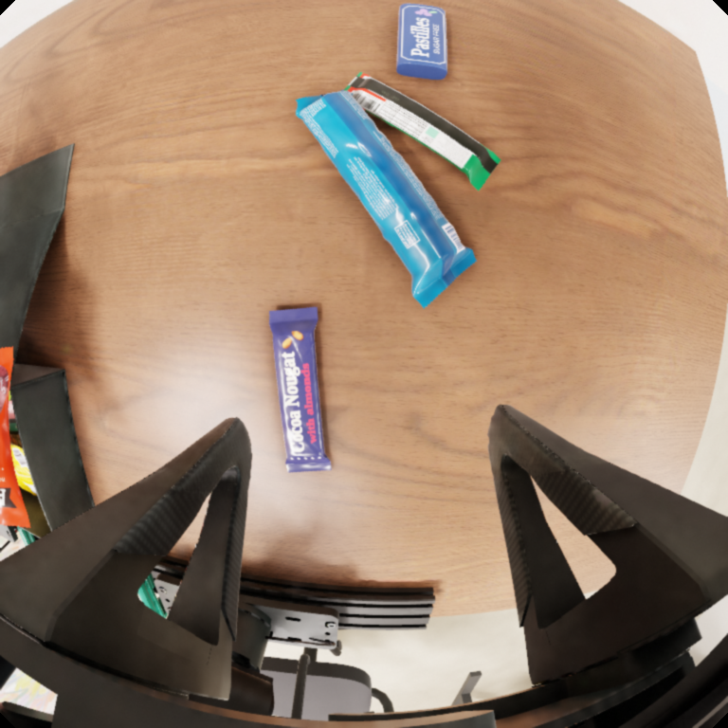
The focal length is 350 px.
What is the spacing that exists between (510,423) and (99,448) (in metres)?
0.39

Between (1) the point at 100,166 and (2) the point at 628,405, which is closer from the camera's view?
(1) the point at 100,166

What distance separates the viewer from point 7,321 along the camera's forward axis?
20.2 centimetres

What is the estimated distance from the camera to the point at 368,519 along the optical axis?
30.0 cm

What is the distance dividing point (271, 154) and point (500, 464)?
0.868ft

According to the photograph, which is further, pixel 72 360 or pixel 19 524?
pixel 72 360

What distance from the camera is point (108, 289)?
0.828ft

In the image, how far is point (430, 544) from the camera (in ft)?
1.01

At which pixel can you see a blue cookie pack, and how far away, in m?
(412,232), 0.213 m

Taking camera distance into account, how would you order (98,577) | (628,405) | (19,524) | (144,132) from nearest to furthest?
(98,577), (19,524), (144,132), (628,405)

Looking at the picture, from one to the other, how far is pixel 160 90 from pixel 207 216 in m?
0.15

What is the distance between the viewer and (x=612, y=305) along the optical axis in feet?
0.85

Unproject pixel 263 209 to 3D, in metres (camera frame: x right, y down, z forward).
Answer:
(-0.077, -0.119, 0.243)

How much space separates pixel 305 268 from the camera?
0.830 ft

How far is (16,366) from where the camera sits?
0.25 metres

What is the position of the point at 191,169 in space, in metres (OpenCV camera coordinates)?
(-0.144, -0.162, 0.233)

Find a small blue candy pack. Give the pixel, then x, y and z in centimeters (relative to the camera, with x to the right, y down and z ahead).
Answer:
[429,31], at (5.4, -27.2, 18.8)

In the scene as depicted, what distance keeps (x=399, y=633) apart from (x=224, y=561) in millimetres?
1757

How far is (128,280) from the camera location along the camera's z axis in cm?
25.1
